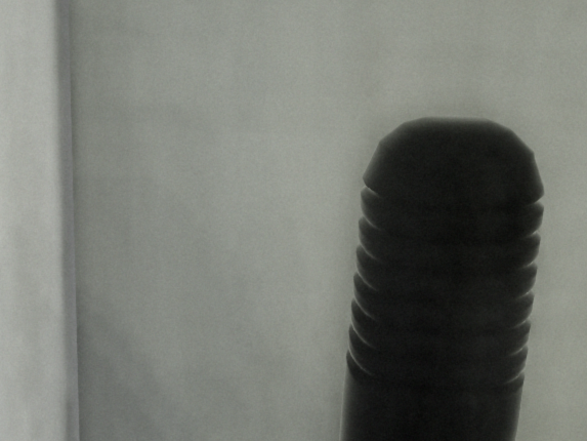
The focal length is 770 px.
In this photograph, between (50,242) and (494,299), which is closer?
(494,299)

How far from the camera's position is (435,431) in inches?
4.93

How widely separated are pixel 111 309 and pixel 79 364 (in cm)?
1.5

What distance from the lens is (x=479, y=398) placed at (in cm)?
12.4

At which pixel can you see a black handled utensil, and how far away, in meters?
(454, 405), 0.124 meters

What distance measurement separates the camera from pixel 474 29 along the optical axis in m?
0.174

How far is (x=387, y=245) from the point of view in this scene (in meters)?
0.118

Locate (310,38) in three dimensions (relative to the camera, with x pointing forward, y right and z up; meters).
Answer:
(0.172, 0.004, 0.039)

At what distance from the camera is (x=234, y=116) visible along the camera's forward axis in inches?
6.78

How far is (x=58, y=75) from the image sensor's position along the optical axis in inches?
6.73

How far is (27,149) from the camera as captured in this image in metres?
0.146

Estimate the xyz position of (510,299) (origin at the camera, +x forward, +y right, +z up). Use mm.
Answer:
(120, 33, -12)

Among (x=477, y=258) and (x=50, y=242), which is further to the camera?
(x=50, y=242)

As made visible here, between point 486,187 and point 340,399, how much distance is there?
8.1 cm

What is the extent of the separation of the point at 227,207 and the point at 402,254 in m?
0.065

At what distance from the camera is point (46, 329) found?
0.519 feet
